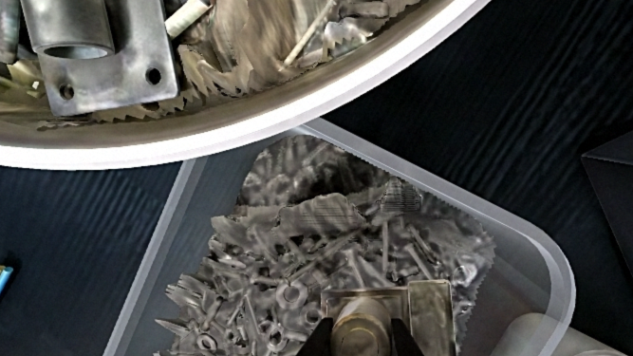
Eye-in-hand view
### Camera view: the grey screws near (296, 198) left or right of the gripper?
Left

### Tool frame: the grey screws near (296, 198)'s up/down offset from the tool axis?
Up 0.4 in

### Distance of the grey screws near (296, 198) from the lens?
Approx. 6.6 in

